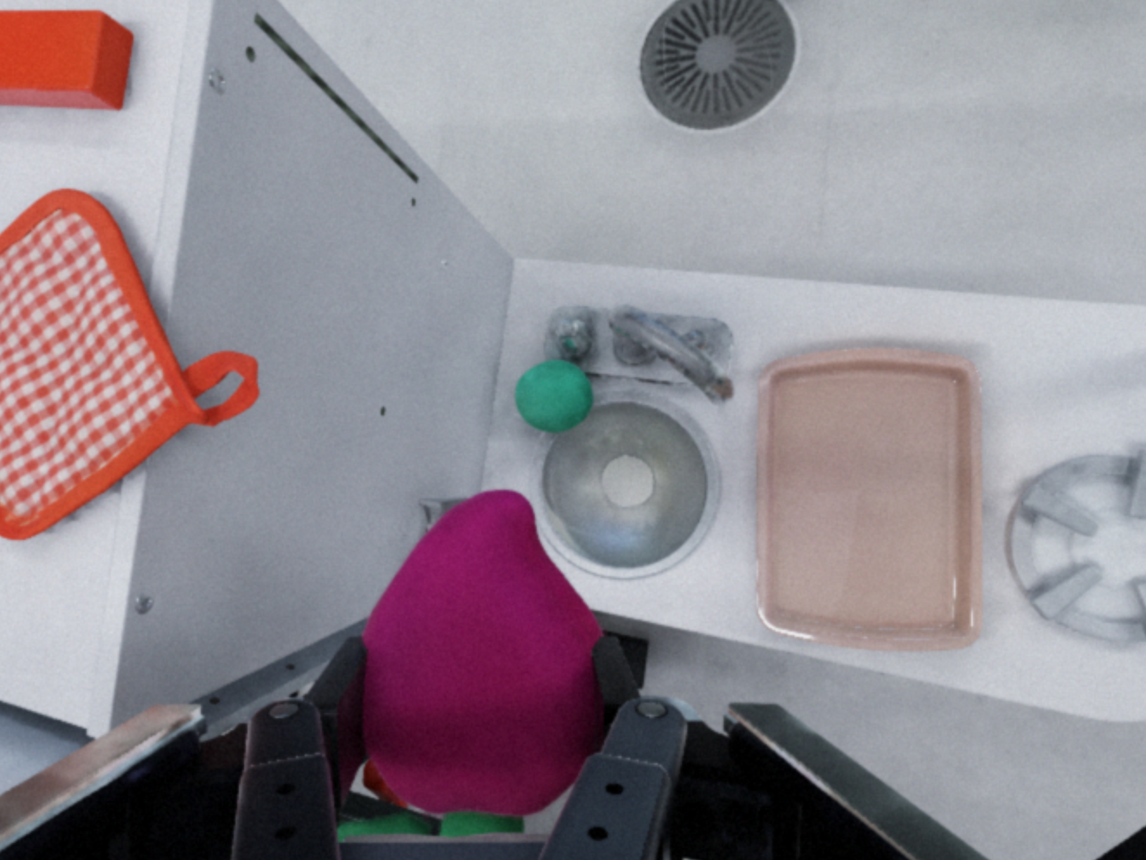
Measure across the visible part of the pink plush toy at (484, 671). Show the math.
Real span ~ 5.0 cm
Edges: (367, 658), (593, 683)
Span in the image = sqrt((593 - 367)**2 + (683 - 658)**2) = 227 px
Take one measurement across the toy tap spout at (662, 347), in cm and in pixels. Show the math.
Real span ~ 9.6 cm
Edges: (609, 315), (735, 391)
Span in the image = sqrt((735 - 609)**2 + (391 - 315)**2) = 147 px
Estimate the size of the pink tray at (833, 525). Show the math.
Real span ~ 22.2 cm
Edges: (869, 348), (869, 650)
Span in the image = 650 - 348 = 302 px
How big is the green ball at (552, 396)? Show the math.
Real span ~ 6.5 cm
Edges: (517, 408), (591, 384)
Span in the image = sqrt((591 - 517)**2 + (408 - 384)**2) = 78 px
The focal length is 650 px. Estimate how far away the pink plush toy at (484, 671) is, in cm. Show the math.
Depth = focal length * real span / span in the image = 650 * 5.0 / 227 = 14.3 cm
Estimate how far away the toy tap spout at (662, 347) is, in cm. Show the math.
Depth = focal length * real span / span in the image = 650 * 9.6 / 147 = 42.4 cm
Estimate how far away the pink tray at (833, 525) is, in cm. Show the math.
Depth = focal length * real span / span in the image = 650 * 22.2 / 302 = 47.8 cm
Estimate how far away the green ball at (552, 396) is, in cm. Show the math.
Depth = focal length * real span / span in the image = 650 * 6.5 / 78 = 54.2 cm
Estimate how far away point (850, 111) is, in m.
0.94
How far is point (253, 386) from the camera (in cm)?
21.1
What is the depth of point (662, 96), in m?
1.01
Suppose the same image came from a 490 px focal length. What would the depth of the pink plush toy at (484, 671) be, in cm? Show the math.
Depth = focal length * real span / span in the image = 490 * 5.0 / 227 = 10.8 cm
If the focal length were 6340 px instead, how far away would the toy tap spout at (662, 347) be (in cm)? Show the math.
Depth = focal length * real span / span in the image = 6340 * 9.6 / 147 = 414.0 cm
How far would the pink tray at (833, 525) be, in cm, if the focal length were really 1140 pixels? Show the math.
Depth = focal length * real span / span in the image = 1140 * 22.2 / 302 = 83.8 cm
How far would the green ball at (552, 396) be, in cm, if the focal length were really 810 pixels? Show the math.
Depth = focal length * real span / span in the image = 810 * 6.5 / 78 = 67.5 cm
